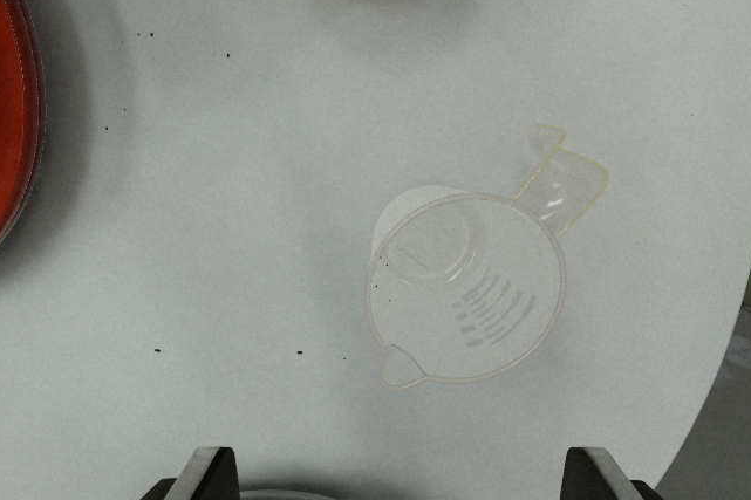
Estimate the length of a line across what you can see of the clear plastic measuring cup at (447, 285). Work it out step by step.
True size ≈ 10.0 cm
Edges: (370, 328), (588, 209)
Size in the image = √((588 − 370)² + (328 − 209)²) = 248 px
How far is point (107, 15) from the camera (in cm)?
19.4
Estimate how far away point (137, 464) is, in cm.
26.9
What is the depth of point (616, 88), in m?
0.224
